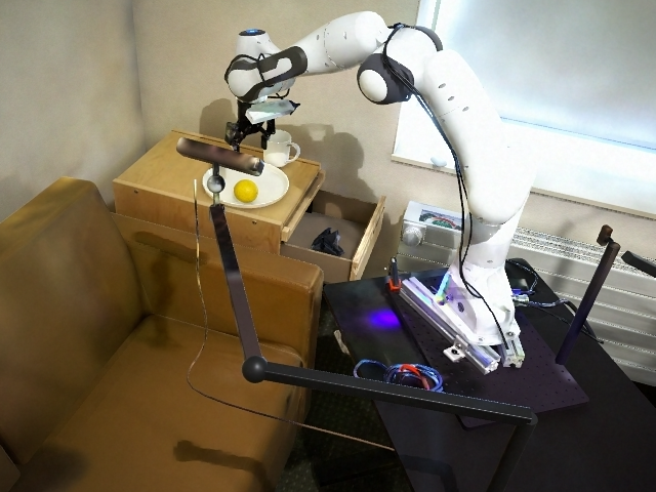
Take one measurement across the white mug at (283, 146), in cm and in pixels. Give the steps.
Actual size ≈ 11.3 cm
Edges: (274, 165), (290, 134)
Size in the image = √((290 − 274)² + (165 − 134)²) = 35 px
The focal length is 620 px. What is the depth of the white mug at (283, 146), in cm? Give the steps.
Depth = focal length × actual size / size in the image = 620 × 11.3 / 35 = 200.2 cm
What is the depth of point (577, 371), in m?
1.43
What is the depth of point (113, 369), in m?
1.66
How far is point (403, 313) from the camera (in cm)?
151.5
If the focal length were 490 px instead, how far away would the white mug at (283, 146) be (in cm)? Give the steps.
Depth = focal length × actual size / size in the image = 490 × 11.3 / 35 = 158.2 cm
